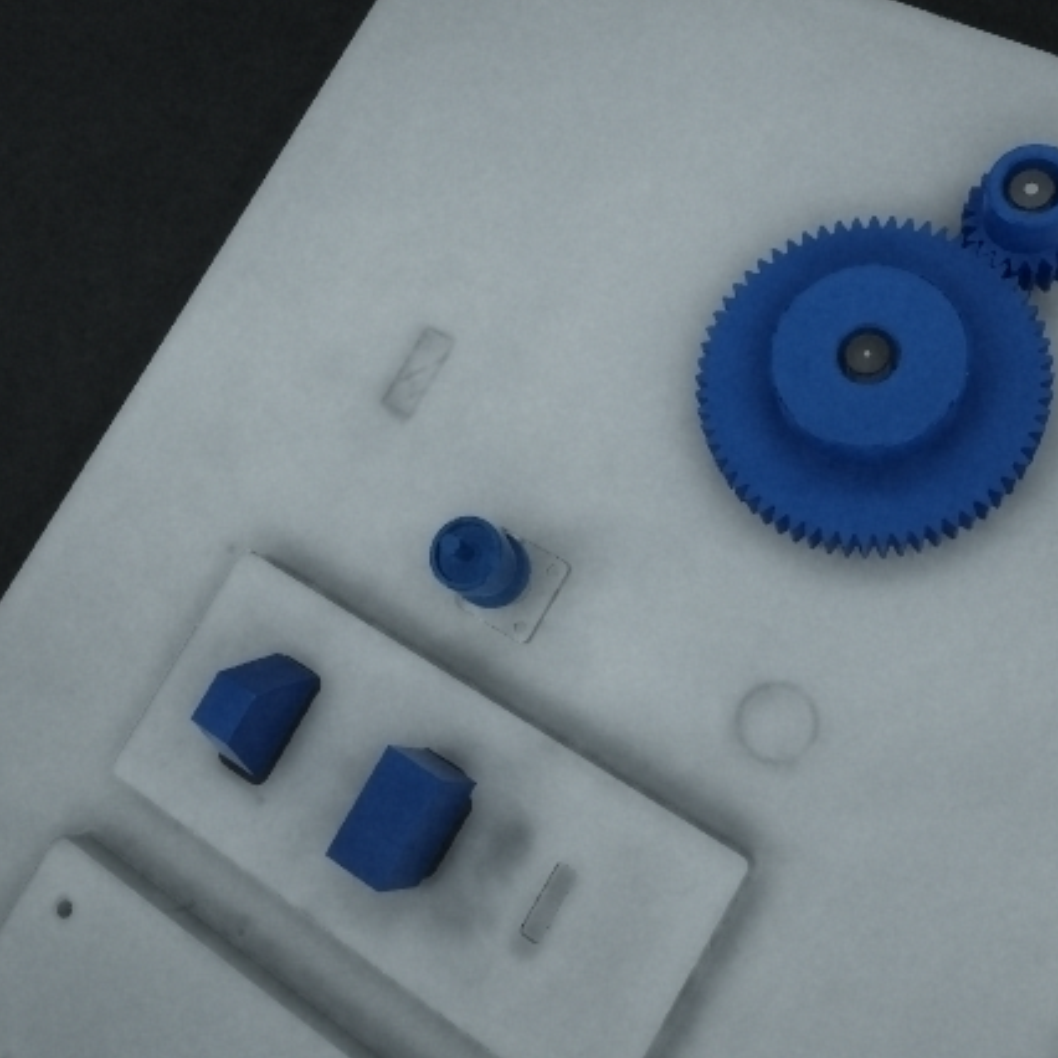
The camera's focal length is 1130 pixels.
The width across the large blue gear at column 791, row 443 works out to 6 cm.
The photo places the blue angular block at column 403, row 795 at a depth of 19 cm.
The actual length of the blue stepped cylinder at column 465, row 560 is close to 2 cm.
